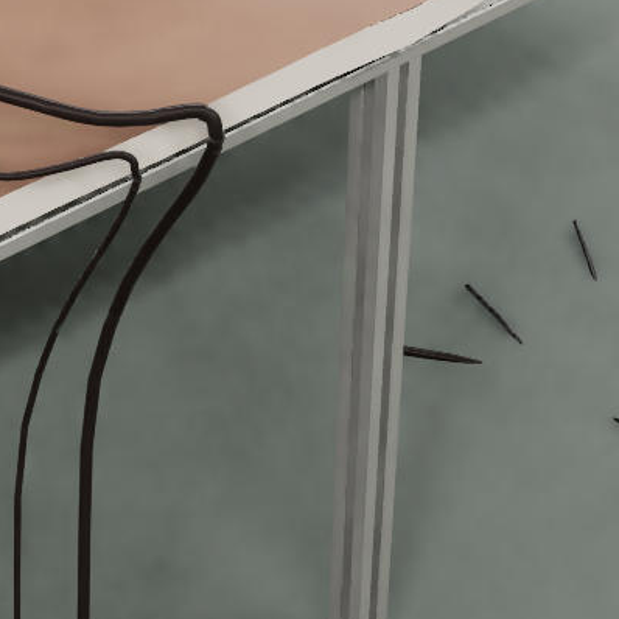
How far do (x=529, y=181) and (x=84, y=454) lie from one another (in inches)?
45.92

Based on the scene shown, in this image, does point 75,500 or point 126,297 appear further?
point 75,500

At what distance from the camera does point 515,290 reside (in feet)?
8.473

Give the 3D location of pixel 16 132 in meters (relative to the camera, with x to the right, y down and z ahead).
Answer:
(-0.198, -0.119, 1.453)

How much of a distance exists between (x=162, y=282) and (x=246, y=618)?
577mm

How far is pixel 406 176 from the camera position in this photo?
175.3 centimetres

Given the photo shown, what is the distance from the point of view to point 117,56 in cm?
154.0

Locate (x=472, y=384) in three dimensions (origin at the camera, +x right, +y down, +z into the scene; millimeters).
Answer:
(182, 84, 2432)

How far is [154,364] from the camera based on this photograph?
8.028 ft

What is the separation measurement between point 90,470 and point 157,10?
393 mm

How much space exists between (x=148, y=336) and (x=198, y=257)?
0.170m

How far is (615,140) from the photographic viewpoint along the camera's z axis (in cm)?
286.3

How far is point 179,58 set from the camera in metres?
1.540

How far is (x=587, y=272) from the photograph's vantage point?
8.580ft

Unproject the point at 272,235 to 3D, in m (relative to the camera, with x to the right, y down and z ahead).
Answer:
(-0.045, -0.091, 2.664)

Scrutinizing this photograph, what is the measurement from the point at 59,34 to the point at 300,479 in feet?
2.751

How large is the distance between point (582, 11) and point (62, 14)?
5.512ft

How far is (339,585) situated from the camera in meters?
2.014

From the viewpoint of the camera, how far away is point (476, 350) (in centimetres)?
248.4
